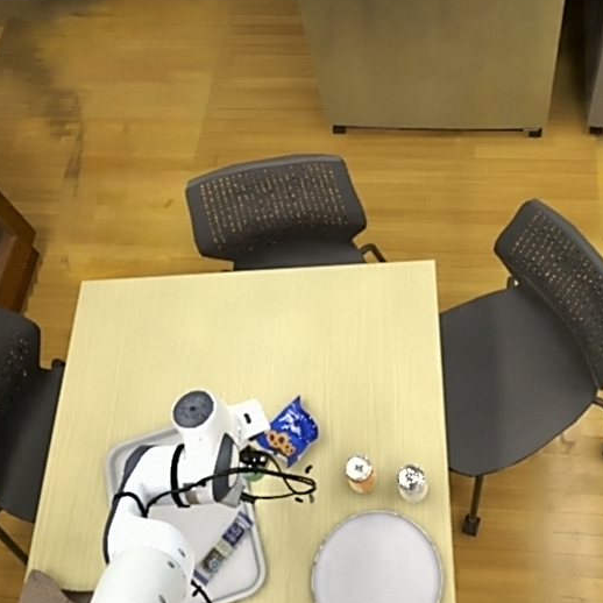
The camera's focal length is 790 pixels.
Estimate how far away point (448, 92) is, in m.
2.77
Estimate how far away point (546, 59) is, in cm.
259.9
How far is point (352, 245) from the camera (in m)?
2.30
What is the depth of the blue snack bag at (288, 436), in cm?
181.4
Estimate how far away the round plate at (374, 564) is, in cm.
161.0
